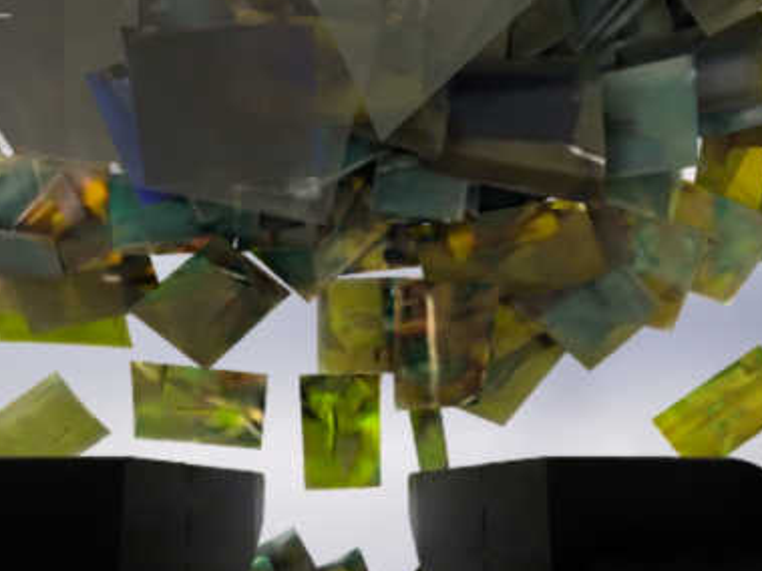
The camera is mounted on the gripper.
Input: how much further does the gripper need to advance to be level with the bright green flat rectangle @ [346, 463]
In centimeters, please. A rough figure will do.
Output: About 5 centimeters, forward only.
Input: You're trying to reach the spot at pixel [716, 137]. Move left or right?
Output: For the spot at pixel [716, 137], it's right.
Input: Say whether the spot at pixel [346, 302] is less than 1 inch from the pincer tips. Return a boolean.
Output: false
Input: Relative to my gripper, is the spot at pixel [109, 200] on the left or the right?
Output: Confirmed: left.
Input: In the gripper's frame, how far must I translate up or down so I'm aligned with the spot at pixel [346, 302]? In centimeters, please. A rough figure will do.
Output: It's 4 centimeters up in the gripper's frame.
